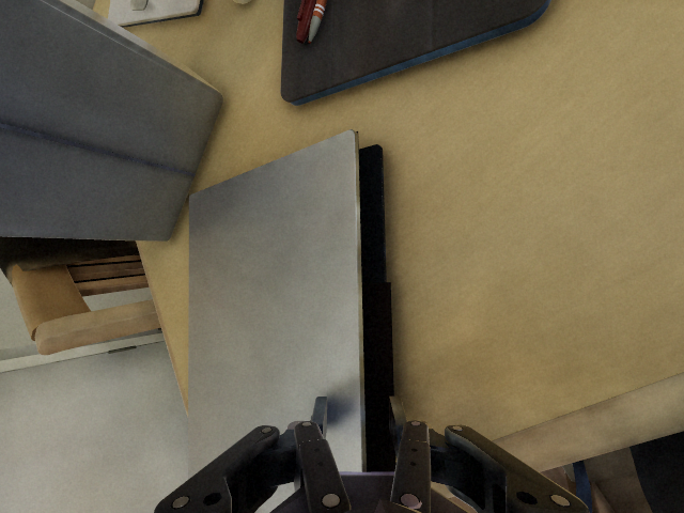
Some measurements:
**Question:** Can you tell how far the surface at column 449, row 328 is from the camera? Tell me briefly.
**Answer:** Looks like 7.4 in.

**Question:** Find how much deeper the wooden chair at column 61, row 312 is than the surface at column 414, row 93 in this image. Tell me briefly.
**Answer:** Looks like 7.5 in.

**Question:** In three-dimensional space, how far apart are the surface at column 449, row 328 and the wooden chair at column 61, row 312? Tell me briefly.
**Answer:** Looks like 18.7 in.

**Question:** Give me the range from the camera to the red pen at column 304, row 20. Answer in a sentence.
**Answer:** Its depth is about 9.3 in.

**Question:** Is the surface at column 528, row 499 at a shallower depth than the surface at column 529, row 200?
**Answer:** Yep.

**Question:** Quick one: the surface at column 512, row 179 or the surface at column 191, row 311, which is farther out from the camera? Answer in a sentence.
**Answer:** I'd go with the surface at column 191, row 311.

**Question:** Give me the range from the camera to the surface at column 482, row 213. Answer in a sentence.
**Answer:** The surface at column 482, row 213 sits about 7.0 in away.

